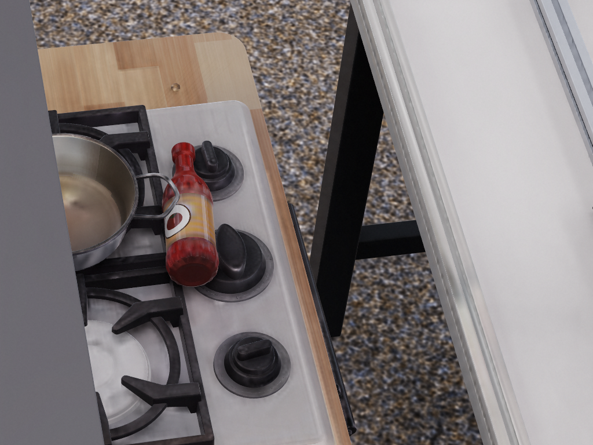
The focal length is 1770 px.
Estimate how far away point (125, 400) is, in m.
1.093
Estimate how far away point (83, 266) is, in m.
1.121
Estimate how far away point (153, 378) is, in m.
1.113
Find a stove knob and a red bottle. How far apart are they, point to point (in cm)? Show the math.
Stove knob: at (249, 358), depth ≈ 110.9 cm
Red bottle: at (194, 260), depth ≈ 111.8 cm
Difference across the image ≈ 7.1 cm
Depth difference = 111.8 - 110.9 = 0.9 cm
Total distance = √(difference across the image² + depth difference²) = √(7.1² + 0.9²) = 7.2 cm
